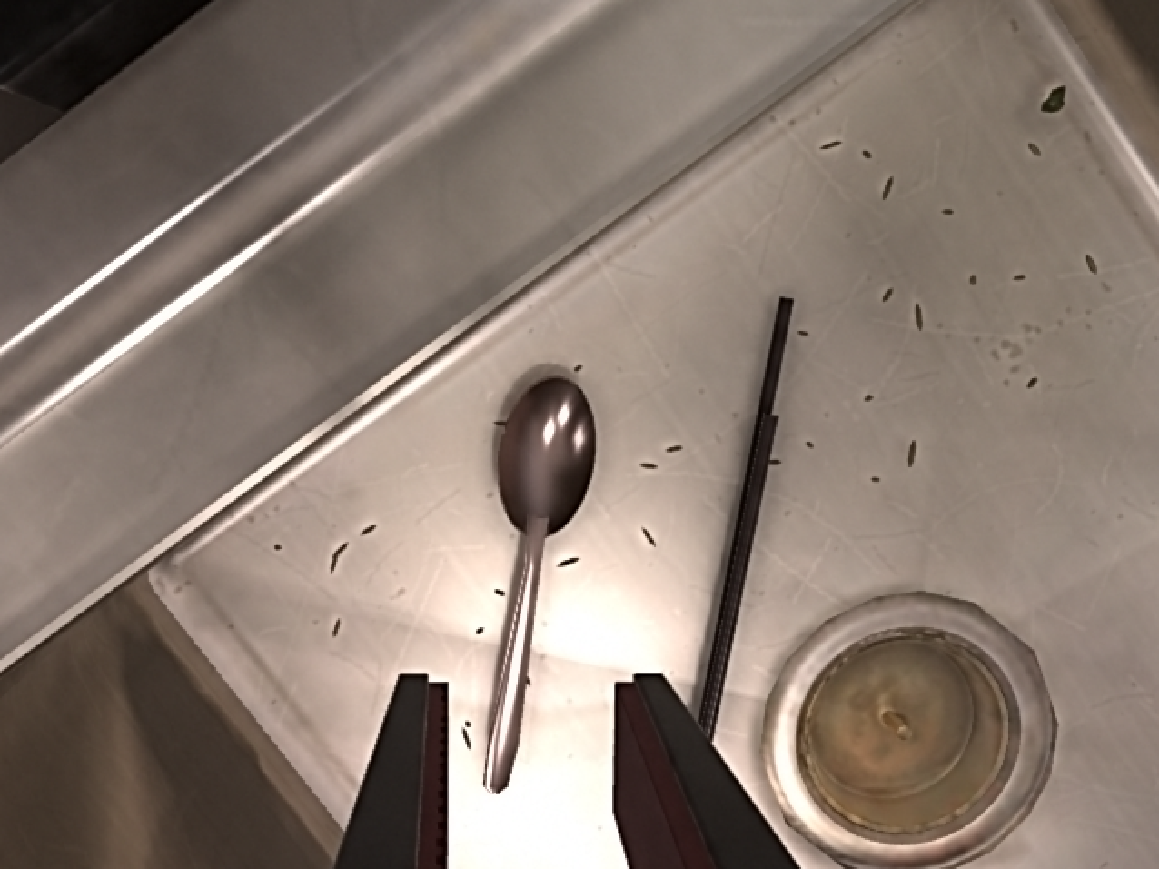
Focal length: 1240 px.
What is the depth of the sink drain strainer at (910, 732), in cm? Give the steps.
Real size ≈ 7.7 cm
Opposite edges: (803, 732), (1007, 732)
Apparent size = 1007 − 803 = 204 px
Depth = focal length × real size ÷ apparent size = 1240 × 7.7 ÷ 204 = 46.8 cm
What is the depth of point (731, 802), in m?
0.14
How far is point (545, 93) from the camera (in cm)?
24.9
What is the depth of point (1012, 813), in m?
0.48
